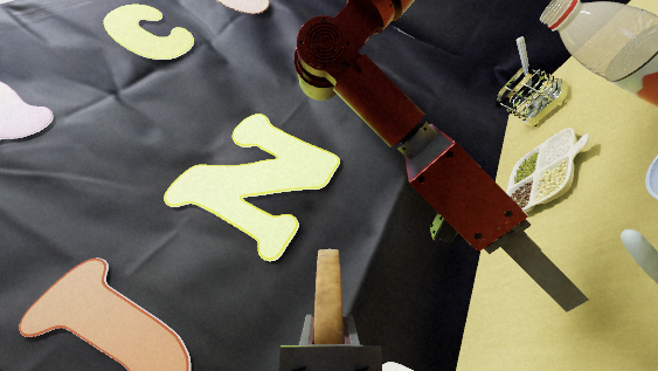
Q: Compared with the metal wire basket at (562, 87), is the bread slice at (327, 302) closer to the camera?
A: Yes.
Q: What's the 3D distance the metal wire basket at (562, 87) to the bread slice at (327, 302)? Round it.
A: 74 cm.
Q: Estimate, in the real 3D scene, the distance from the spot at (50, 95) to the clear plastic bottle at (621, 50). Round it.
A: 100 cm.
Q: What depth does the camera see the clear plastic bottle at (621, 50) at? Round it.
A: 29 cm.
Q: Depth to the spot at (36, 66), please. Round it.
A: 72 cm.
Q: What's the as-the-crow-flies distance from the white divided tray at (537, 174) to the spot at (36, 66)? Round it.
A: 112 cm.
Q: Which is closer to the camera if you compare the white divided tray at (537, 174) and the spot at (338, 186)?
A: The white divided tray at (537, 174).
